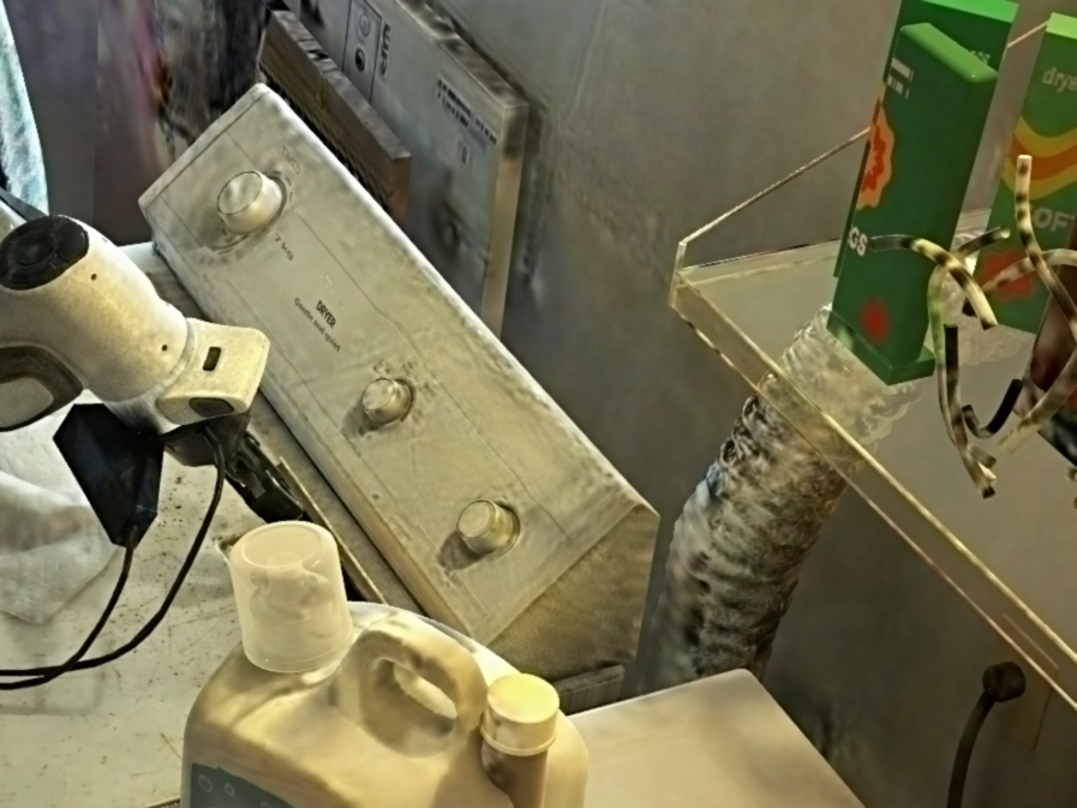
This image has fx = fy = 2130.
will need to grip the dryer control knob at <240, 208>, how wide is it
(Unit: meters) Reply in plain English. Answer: The estimated width of the dryer control knob at <240, 208> is 0.06 m.
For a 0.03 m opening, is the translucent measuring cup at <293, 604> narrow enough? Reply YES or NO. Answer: NO
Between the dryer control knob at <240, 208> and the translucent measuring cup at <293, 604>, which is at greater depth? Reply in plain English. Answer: Given the dryer control knob at <240, 208> and the translucent measuring cup at <293, 604>, the farther one from the lens is the dryer control knob.
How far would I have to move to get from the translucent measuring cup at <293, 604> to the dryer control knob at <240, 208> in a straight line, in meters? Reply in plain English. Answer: The translucent measuring cup at <293, 604> and the dryer control knob at <240, 208> sit about 0.83 m from each other.
